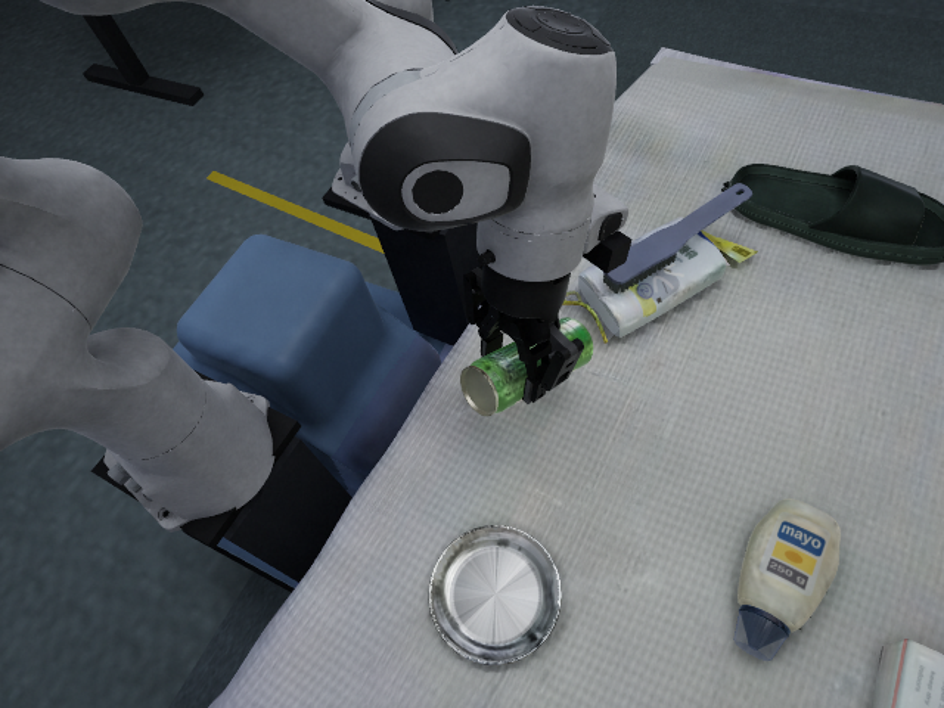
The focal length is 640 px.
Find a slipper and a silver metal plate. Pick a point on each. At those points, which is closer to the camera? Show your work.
Slipper: at (851, 224), depth ≈ 78.3 cm
Silver metal plate: at (487, 608), depth ≈ 64.9 cm
Compare the depths: 64.9 < 78.3
Closer: silver metal plate
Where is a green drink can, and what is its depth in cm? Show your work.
Position in the image: (494, 378)
Opposite edges: (483, 357), (508, 407)
Apparent span = √((508 − 483)² + (407 − 357)²) = 56 px
Actual span ≈ 5.5 cm
Distance = focal length × actual span ÷ apparent span = 640 × 5.5 ÷ 56 = 62.9 cm
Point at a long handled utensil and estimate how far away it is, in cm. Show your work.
Position in the image: (624, 278)
Opposite edges: (605, 283), (752, 193)
Apparent span = √((752 − 605)² + (283 − 193)²) = 172 px
Actual span ≈ 21.1 cm
Distance = focal length × actual span ÷ apparent span = 640 × 21.1 ÷ 172 = 78.5 cm
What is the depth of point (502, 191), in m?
0.410
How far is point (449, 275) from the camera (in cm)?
102.1
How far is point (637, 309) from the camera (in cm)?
76.6
